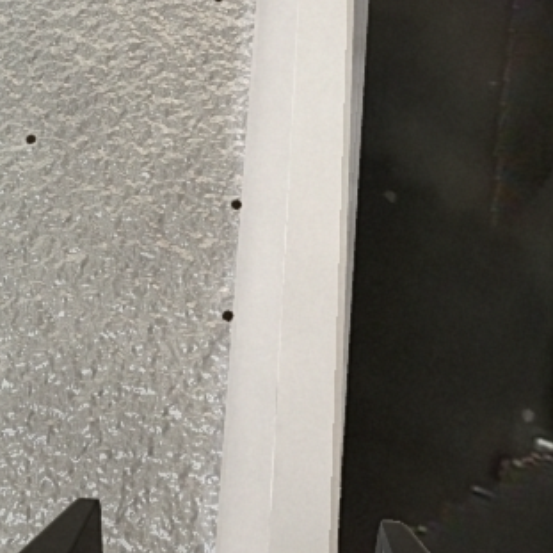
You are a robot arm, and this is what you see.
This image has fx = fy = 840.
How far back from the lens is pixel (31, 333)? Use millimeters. Estimated at 180 mm.
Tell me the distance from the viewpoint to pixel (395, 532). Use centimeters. About 10.3 cm.
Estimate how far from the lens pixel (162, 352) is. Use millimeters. Depth: 180 mm.
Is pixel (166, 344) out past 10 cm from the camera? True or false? True
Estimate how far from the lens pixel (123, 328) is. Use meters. That's 0.181 m.
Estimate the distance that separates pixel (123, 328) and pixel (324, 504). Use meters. Close to 0.059 m.
